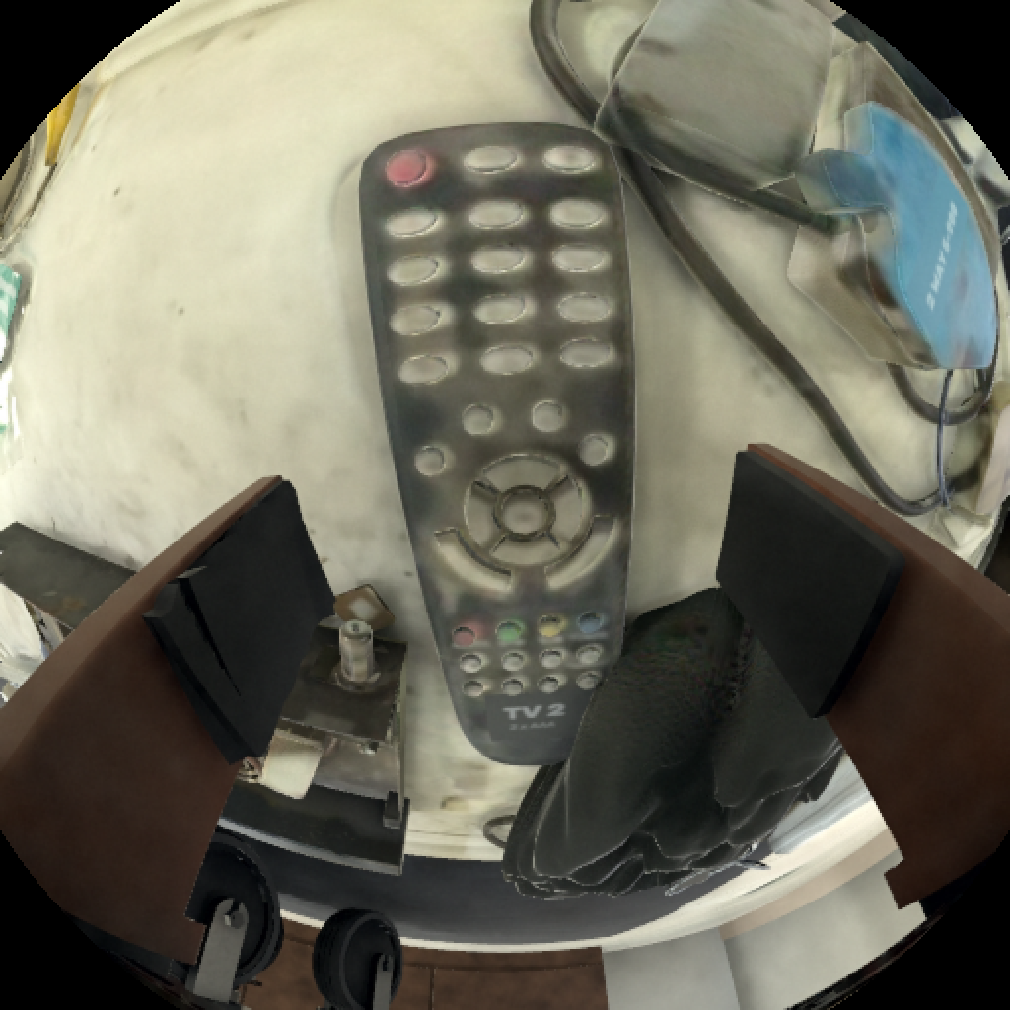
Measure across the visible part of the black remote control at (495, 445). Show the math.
True size ≈ 5.3 cm
Edge pixels: (390, 456), (636, 431)
Apparent size = √((636 − 390)² + (456 − 431)²) = 247 px
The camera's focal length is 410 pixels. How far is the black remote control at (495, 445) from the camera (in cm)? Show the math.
Depth = focal length × true size / apparent size = 410 × 5.3 / 247 = 8.8 cm
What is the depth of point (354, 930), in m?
0.32
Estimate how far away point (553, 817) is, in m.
0.10
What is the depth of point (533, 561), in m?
0.10
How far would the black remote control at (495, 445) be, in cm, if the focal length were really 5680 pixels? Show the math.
Depth = focal length × true size / apparent size = 5680 × 5.3 / 247 = 121.9 cm
